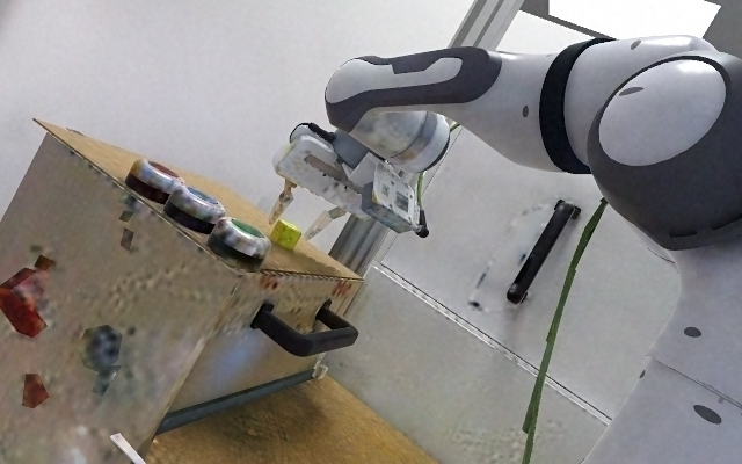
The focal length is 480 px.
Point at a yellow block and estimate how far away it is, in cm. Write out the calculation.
Pixel: (282, 233)
Edge pixels: (273, 227), (297, 241)
Span in pixels = sqrt((297 - 273)**2 + (241 - 227)**2) = 28 px
Actual span ~ 4.7 cm
Depth = focal length * actual span / span in pixels = 480 * 4.7 / 28 = 80.6 cm
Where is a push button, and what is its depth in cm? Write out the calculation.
Pixel: (153, 187)
Edge pixels: (147, 198), (161, 171)
Span in pixels = sqrt((161 - 147)**2 + (198 - 171)**2) = 30 px
Actual span ~ 3.8 cm
Depth = focal length * actual span / span in pixels = 480 * 3.8 / 30 = 60.8 cm
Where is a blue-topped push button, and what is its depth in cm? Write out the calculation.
Pixel: (193, 207)
Edge pixels: (186, 227), (200, 198)
Span in pixels = sqrt((200 - 186)**2 + (227 - 198)**2) = 32 px
Actual span ~ 3.9 cm
Depth = focal length * actual span / span in pixels = 480 * 3.9 / 32 = 58.5 cm
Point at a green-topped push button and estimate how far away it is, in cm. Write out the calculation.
Pixel: (240, 253)
Edge pixels: (212, 230), (266, 257)
Span in pixels = sqrt((266 - 212)**2 + (257 - 230)**2) = 60 px
Actual span ~ 7.0 cm
Depth = focal length * actual span / span in pixels = 480 * 7.0 / 60 = 56.0 cm
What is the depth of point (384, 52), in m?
1.45
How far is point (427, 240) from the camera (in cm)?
95.2
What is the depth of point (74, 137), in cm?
71.2
